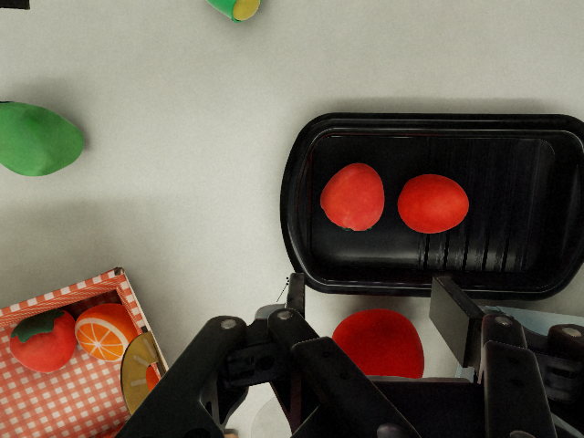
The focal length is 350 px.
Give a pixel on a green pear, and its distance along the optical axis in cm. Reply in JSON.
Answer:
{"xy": [39, 128], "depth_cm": 26.6}

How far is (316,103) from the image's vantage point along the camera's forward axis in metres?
0.305

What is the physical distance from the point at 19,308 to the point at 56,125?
141 mm

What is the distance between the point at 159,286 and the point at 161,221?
6.7 centimetres

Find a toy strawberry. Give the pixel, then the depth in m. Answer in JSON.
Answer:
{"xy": [352, 206], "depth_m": 0.267}

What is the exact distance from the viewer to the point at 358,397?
0.254ft

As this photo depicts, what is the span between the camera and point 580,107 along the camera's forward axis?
11.51 inches

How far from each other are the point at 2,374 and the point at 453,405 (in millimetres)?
390

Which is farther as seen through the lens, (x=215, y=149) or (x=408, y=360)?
(x=215, y=149)

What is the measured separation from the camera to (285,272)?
1.109 ft

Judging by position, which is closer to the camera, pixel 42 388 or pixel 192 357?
pixel 192 357

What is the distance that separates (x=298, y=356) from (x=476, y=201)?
276 mm

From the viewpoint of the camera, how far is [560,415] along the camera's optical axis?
0.360 ft

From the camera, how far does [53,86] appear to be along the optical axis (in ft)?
1.041

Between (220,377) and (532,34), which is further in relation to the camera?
(532,34)

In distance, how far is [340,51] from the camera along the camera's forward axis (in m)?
0.296

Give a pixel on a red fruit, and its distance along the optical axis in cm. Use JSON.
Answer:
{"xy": [38, 352], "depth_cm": 28.2}

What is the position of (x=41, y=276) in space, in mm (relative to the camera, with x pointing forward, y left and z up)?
(356, 254, -58)

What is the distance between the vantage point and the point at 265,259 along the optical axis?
1.104ft

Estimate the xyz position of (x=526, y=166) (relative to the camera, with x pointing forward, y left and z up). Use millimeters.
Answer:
(303, -202, 45)
